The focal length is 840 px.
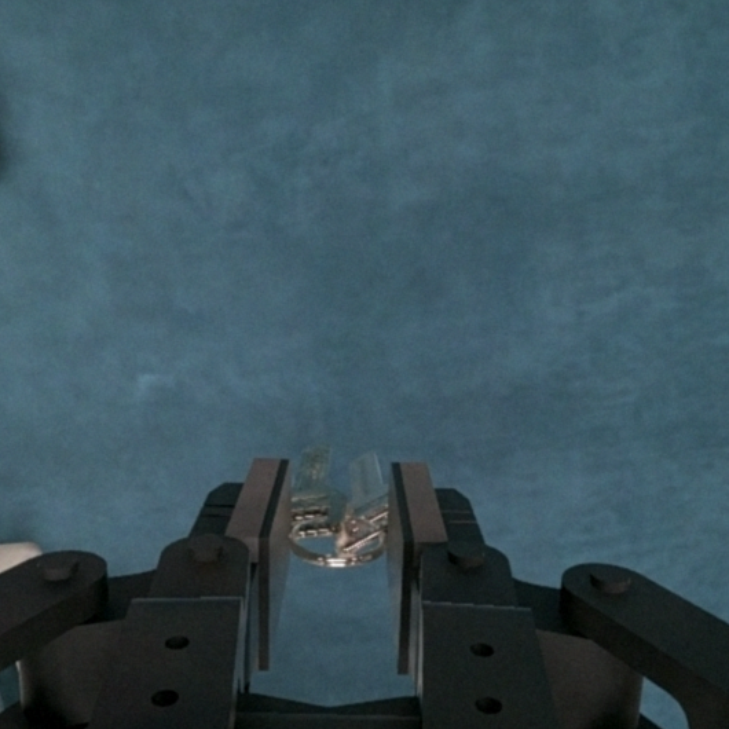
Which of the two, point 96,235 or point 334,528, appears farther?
point 96,235

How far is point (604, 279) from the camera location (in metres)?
0.24

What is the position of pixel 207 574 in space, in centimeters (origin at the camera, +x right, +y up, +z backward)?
(-2.0, -2.7, -10.8)

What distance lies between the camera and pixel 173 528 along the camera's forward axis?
10.59 inches

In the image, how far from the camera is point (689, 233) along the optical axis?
240mm

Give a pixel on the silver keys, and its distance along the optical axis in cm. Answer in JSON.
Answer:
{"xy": [352, 531], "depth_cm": 16.6}

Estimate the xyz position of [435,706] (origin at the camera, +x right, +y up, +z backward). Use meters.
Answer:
(0.006, -0.031, -0.076)

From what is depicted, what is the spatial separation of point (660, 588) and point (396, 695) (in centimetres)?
19.7

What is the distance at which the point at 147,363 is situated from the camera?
0.832ft

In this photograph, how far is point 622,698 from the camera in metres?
0.11

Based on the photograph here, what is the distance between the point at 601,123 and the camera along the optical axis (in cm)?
23.2

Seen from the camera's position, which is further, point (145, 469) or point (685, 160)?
point (145, 469)

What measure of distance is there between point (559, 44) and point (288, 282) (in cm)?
9.9

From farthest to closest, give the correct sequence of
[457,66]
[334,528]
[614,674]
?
[457,66] → [334,528] → [614,674]

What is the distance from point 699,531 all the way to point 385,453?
10.3cm

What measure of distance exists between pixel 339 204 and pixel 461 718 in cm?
18.3

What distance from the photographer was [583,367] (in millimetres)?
251

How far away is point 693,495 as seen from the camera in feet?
0.86
